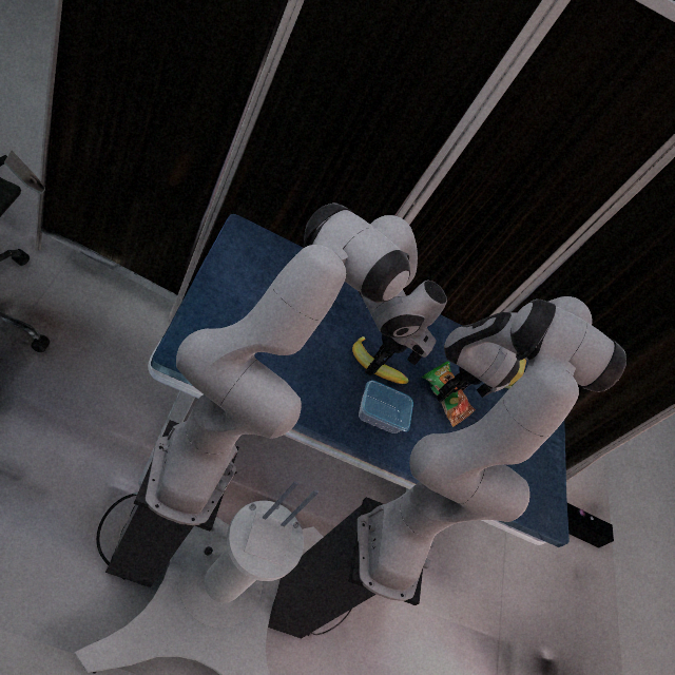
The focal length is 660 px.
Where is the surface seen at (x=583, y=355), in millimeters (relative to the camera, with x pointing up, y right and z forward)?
(-33, 440, 1173)

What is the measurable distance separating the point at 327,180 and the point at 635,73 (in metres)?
0.82

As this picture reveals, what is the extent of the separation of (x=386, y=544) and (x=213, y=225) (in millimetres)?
1193

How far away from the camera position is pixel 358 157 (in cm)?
179.5

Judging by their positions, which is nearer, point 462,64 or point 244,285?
point 462,64

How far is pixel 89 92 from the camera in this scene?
1.91 metres

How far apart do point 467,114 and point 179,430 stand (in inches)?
39.82

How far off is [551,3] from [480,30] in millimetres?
157

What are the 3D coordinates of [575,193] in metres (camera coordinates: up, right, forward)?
(0.389, 0.642, 1.775)

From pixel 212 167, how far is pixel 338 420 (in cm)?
85.3

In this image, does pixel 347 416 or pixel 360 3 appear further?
pixel 347 416

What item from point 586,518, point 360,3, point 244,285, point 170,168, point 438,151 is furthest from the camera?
point 586,518

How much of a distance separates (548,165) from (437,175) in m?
0.29

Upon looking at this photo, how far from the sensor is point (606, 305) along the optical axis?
6.427 ft

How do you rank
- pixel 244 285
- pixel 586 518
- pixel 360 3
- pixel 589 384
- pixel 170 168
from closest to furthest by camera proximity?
pixel 589 384, pixel 360 3, pixel 244 285, pixel 170 168, pixel 586 518

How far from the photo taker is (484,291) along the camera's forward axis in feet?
6.88

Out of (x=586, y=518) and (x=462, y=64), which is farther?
(x=586, y=518)

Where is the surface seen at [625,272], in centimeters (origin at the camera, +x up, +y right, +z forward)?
(18.5, 82.1, 187.1)

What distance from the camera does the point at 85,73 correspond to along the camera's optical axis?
186.7cm

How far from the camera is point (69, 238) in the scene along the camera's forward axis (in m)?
2.39

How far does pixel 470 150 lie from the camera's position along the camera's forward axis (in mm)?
1691

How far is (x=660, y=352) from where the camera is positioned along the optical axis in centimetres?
197.1

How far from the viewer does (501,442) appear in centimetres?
120.1
